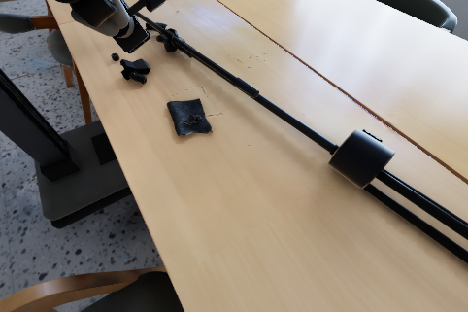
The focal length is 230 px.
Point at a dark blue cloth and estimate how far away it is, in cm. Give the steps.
Position in the image: (184, 109)
Opposite edges: (173, 123), (204, 112)
Apparent size = sqrt((204 - 173)**2 + (123 - 112)**2) = 33 px
Actual size ~ 8.3 cm
Distance = focal length * actual size / apparent size = 230 * 8.3 / 33 = 57.8 cm
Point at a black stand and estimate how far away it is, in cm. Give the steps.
Position in the image: (351, 156)
Opposite edges: (332, 168), (359, 130)
Apparent size = sqrt((359 - 332)**2 + (168 - 130)**2) = 47 px
Actual size ~ 8.6 cm
Distance = focal length * actual size / apparent size = 230 * 8.6 / 47 = 42.1 cm
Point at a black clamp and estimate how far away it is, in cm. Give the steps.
Position in the image: (136, 70)
Opposite edges: (123, 66), (148, 72)
Apparent size = sqrt((148 - 123)**2 + (72 - 66)**2) = 26 px
Actual size ~ 7.3 cm
Distance = focal length * actual size / apparent size = 230 * 7.3 / 26 = 64.6 cm
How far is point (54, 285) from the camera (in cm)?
44.6
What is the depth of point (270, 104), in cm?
55.9
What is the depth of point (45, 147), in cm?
96.4
